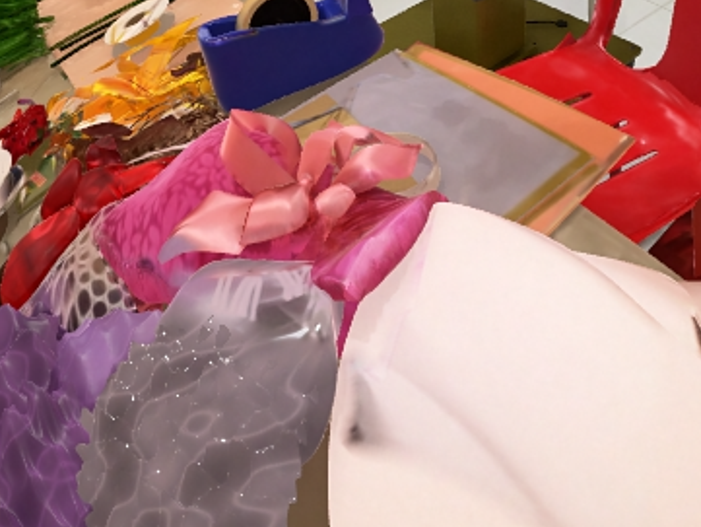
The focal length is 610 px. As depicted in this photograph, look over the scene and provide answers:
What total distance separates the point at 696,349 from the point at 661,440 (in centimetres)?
7.5

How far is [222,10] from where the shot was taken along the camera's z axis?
0.823m

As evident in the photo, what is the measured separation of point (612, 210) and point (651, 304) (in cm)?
41.8

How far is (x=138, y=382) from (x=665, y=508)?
0.317 m

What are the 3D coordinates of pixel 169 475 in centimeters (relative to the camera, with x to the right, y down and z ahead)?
(-10.7, 12.2, 32.9)

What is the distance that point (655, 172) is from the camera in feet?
2.505

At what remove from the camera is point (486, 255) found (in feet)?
1.173

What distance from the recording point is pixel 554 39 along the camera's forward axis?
3.825 feet

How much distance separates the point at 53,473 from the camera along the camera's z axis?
34.5 centimetres

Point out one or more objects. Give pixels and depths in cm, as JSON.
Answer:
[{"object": "grey patterned wrapping", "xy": [202, 405], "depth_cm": 34.8}, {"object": "blue tape dispenser", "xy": [348, 14], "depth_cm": 64.1}]

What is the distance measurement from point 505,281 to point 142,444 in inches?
9.43

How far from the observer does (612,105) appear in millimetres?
866

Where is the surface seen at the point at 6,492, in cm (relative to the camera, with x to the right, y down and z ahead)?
(-22.9, 14.9, 33.7)

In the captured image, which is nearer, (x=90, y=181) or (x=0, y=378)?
(x=0, y=378)

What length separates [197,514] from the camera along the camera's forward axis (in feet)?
1.014

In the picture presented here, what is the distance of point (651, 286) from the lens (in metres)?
0.372

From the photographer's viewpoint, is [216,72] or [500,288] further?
[216,72]

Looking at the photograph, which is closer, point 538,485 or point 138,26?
point 538,485
